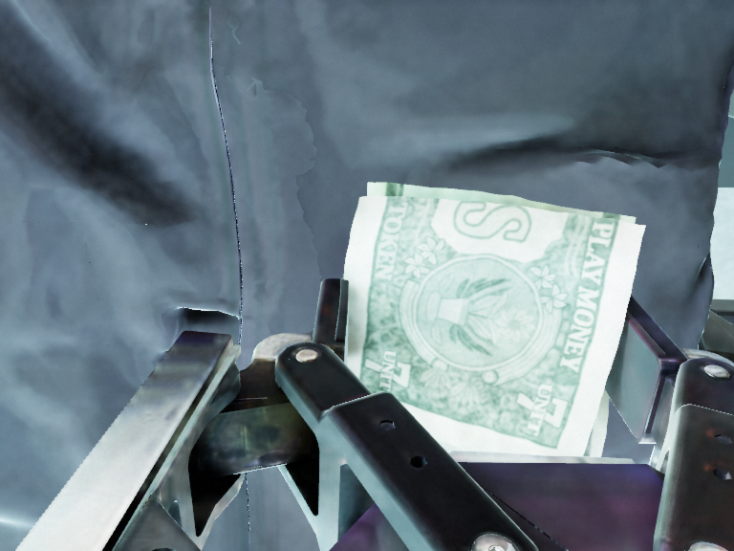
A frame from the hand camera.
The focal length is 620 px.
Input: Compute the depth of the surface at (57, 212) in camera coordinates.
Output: The depth is 201 mm.
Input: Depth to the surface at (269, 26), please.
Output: 188 mm or so.
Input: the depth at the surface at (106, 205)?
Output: Depth: 200 mm.
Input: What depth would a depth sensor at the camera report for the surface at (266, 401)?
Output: 115 mm, roughly.
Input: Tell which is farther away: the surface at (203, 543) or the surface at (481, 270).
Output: The surface at (481, 270) is farther.
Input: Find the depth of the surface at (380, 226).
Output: It's 150 mm away.
